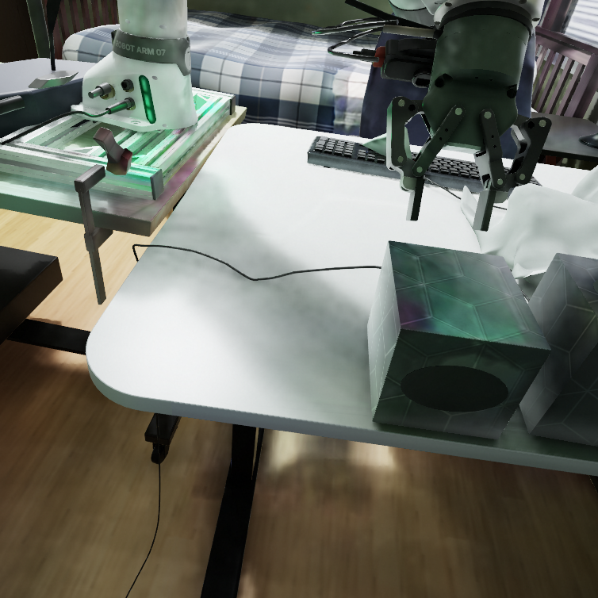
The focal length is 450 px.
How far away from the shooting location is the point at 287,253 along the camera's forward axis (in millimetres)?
597

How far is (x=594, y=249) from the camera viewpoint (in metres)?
0.564

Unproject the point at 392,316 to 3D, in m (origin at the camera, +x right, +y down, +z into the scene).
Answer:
(0.076, 0.015, 0.363)

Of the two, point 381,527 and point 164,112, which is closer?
point 164,112

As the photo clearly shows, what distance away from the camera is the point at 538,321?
42.0 centimetres

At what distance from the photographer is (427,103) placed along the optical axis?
39.0cm

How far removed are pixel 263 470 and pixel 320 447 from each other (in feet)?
0.540

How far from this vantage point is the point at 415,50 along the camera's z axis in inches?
17.59

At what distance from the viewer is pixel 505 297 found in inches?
14.77

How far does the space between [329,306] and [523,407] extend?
22.1 cm

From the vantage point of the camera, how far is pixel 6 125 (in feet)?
2.347

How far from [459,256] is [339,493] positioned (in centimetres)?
85.3

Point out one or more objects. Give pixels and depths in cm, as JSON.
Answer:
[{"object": "black keyboard", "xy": [350, 158], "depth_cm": 85.4}]

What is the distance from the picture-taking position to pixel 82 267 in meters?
1.687

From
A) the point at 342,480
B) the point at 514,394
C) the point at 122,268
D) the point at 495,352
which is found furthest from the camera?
the point at 122,268

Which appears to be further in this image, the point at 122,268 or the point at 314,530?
the point at 122,268

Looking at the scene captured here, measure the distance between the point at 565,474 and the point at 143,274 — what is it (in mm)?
1247

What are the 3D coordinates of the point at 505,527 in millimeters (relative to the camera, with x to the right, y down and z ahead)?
(497, 551, 1076)
